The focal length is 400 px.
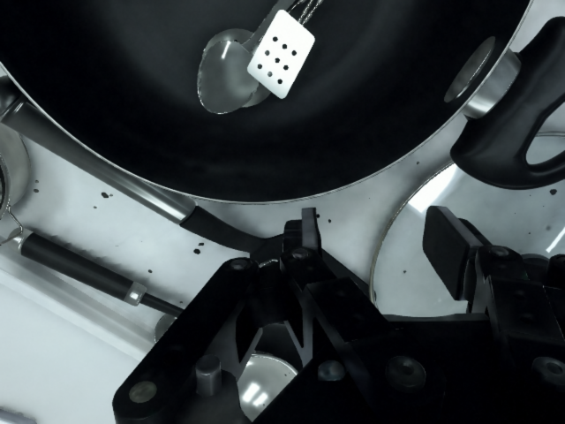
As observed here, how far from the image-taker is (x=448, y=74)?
0.211m

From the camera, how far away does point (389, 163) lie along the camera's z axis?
0.199 meters

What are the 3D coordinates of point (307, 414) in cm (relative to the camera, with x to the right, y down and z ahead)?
(0.5, 3.7, 7.3)

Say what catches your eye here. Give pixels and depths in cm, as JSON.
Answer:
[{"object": "wire-handled utensil", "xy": [243, 37], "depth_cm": 26.1}, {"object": "small slotted steel turner", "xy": [280, 28], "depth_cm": 25.2}, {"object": "black utensil", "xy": [79, 269], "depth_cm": 30.8}, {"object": "metal spoon", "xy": [234, 84], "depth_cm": 26.2}]

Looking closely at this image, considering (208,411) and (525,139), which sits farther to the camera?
(525,139)

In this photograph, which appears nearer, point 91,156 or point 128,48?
point 91,156

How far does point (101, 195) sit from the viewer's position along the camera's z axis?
306 millimetres

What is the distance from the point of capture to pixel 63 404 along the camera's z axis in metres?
0.409

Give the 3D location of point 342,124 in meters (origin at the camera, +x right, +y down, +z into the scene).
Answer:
(0.041, -0.059, 0.270)

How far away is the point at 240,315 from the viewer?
121 mm

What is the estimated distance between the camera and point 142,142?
0.739ft

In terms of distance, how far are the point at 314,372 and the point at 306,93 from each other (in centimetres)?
22.8

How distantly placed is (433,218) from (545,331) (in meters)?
0.079

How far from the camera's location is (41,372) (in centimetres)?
38.8

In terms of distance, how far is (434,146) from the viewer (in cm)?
30.8

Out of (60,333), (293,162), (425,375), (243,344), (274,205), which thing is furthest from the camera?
(60,333)

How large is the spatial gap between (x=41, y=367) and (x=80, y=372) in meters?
0.037
